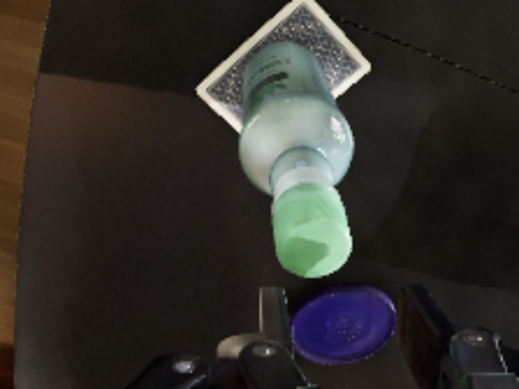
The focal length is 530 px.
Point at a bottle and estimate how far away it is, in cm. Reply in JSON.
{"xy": [286, 91], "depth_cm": 22.8}
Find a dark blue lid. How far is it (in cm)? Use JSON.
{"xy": [367, 320], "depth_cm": 42.1}
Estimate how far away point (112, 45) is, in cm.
29.6
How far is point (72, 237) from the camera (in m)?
0.37
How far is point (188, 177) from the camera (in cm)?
34.7
